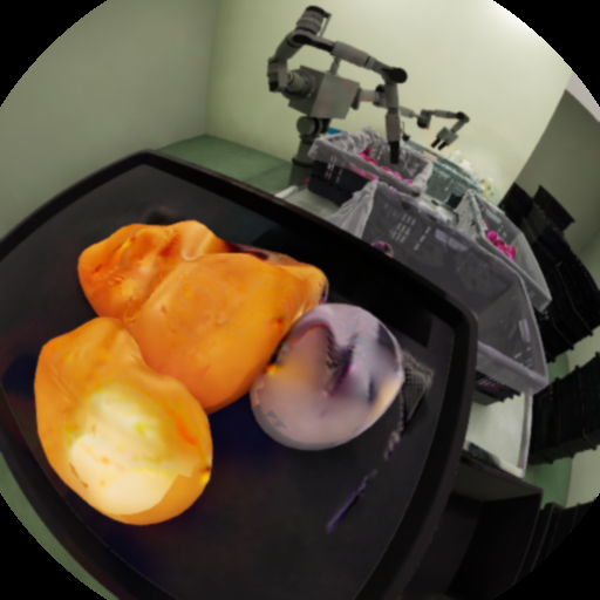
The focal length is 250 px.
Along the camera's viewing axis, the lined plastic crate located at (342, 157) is 27.5 in out.
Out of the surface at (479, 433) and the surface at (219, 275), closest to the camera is the surface at (219, 275).
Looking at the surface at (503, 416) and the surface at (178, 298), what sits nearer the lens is the surface at (178, 298).
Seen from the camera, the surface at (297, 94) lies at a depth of 32.0 in.
